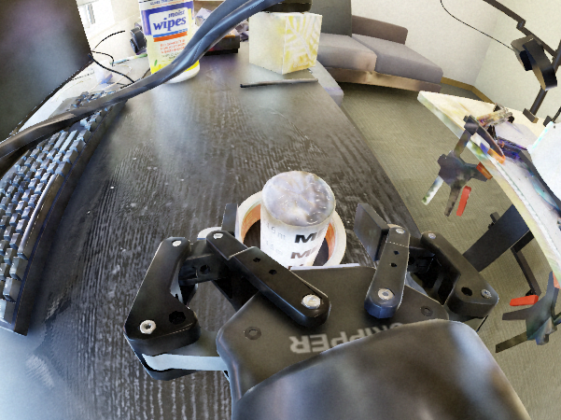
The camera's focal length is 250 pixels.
what correction lines the end effector up with pixel x=208, y=136? horizontal and vertical
Use a full sentence. The sideways and vertical offset from the gripper's axis to pixel x=208, y=136 is 3.5 in to the left and 0.8 in up.
what correction lines the end effector up with pixel x=298, y=35? horizontal and vertical
Use a full sentence. The sideways and vertical offset from the gripper's axis to pixel x=298, y=35 is 2.5 in to the right and 8.2 in up.
Please find the distance between the yellow patterned tissue box near x=275, y=33 and the gripper's fingertips. Use a full sentence. Right now, the yellow patterned tissue box near x=275, y=33 is 16.8 in from the gripper tips.
from the fingertips, is the dark thin stick under 30 in away
Write 1 for yes and 0 for no. 1
Euclidean distance, fingertips → pixel x=352, y=165? Use a full sentence. The gap from the gripper tips to pixel x=352, y=165 is around 6.5 in.
